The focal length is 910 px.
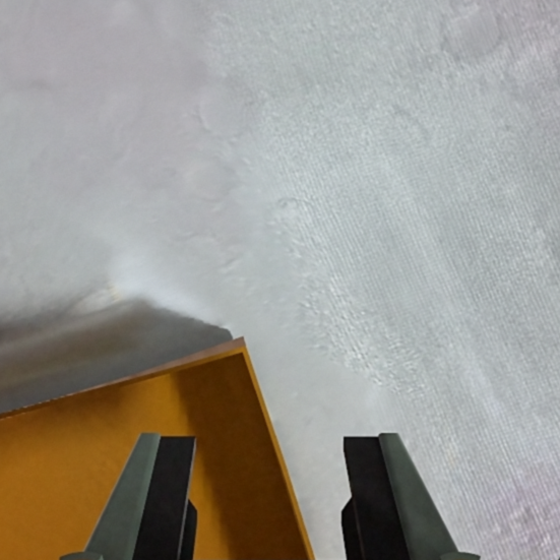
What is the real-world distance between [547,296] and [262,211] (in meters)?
0.113

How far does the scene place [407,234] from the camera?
1.163 feet

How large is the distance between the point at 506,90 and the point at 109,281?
0.565 ft

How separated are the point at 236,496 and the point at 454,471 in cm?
8.0

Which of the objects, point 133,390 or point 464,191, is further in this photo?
point 464,191

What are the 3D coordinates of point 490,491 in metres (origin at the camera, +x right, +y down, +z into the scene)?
(0.076, 0.076, 0.330)

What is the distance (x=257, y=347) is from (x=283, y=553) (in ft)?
0.240

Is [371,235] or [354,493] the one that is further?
[371,235]

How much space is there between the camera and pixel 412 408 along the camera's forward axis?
1.099ft

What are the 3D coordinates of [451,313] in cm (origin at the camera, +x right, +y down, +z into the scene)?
(6.5, 1.3, 34.7)

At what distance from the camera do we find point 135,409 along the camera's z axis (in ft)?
1.045

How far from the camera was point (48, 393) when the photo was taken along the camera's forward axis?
1.067 feet

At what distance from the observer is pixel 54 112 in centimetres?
35.3

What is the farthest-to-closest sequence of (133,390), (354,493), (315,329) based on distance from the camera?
(315,329)
(133,390)
(354,493)

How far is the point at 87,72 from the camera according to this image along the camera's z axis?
1.166ft

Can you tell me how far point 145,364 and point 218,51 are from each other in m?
0.128

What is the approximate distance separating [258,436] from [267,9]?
6.64 inches

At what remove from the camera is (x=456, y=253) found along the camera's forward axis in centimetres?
35.2

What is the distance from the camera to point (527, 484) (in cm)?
33.1

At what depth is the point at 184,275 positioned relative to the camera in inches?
13.30

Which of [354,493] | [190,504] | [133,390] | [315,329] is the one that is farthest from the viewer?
[315,329]

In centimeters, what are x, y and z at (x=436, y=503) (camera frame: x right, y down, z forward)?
(5.6, 8.0, 32.8)

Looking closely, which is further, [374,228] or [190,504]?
[374,228]
